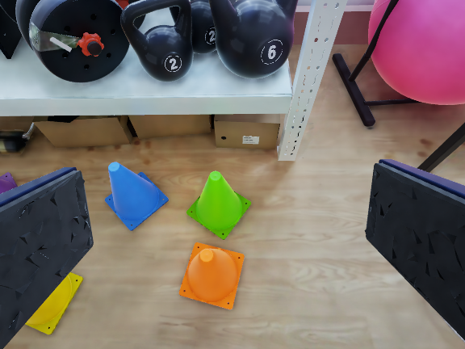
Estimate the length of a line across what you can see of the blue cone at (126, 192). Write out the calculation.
Physical size ≈ 12.7 cm
Edges: (110, 206), (146, 176)
Apparent size = sqrt((146 - 110)^2 + (206 - 176)^2) = 47 px
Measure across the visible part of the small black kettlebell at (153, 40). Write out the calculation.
Physical size ≈ 13.1 cm
Edges: (128, 40), (191, 40)
Apparent size = 191 - 128 = 63 px
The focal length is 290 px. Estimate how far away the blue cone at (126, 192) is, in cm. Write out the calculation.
Distance from the camera = focal length * physical size / apparent size = 290 * 12.7 / 47 = 78.4 cm
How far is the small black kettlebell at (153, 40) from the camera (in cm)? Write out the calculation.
Distance from the camera = focal length * physical size / apparent size = 290 * 13.1 / 63 = 60.3 cm
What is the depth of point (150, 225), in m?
0.750
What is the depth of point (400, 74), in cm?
79.1
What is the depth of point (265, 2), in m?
0.568
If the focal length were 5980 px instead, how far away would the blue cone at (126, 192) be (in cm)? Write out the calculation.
Distance from the camera = focal length * physical size / apparent size = 5980 * 12.7 / 47 = 1615.9 cm
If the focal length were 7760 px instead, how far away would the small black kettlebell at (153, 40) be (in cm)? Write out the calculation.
Distance from the camera = focal length * physical size / apparent size = 7760 * 13.1 / 63 = 1613.6 cm
